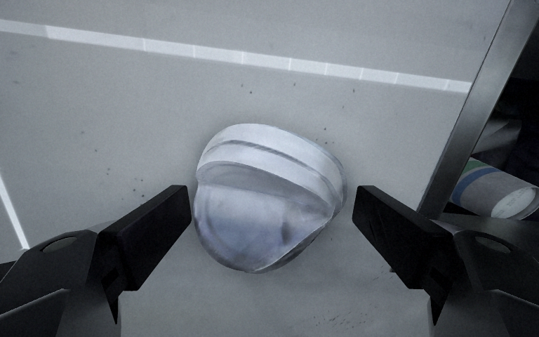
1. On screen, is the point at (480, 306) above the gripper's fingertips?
No.
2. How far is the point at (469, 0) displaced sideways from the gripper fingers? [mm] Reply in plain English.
95 mm to the right or so.
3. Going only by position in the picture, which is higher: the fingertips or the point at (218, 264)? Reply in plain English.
The fingertips are higher in the picture.
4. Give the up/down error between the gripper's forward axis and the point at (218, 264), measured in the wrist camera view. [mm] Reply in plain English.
Target offset 65 mm down.
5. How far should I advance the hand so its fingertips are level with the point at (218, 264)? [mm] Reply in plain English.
About 9 mm, forward only.
